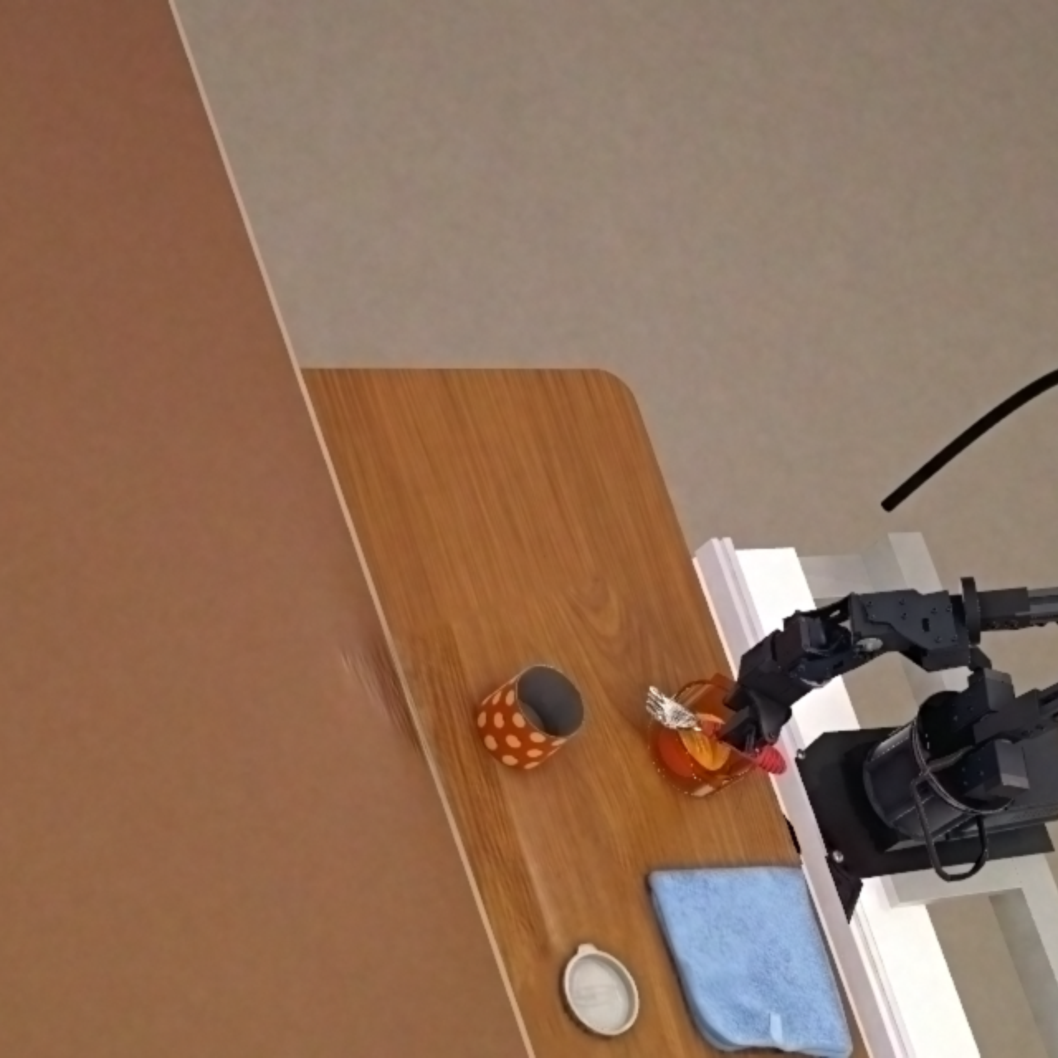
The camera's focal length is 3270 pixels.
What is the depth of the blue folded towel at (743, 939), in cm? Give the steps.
Actual size ≈ 14.3 cm
Endpoints: (722, 868), (775, 1047)
Size in pixels = sqrt((775 - 722)^2 + (1047 - 868)^2) = 187 px
Depth = focal length * actual size / size in pixels = 3270 * 14.3 / 187 = 250.1 cm
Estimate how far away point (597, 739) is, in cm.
251.8
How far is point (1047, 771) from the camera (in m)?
2.670
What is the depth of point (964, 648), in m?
2.343
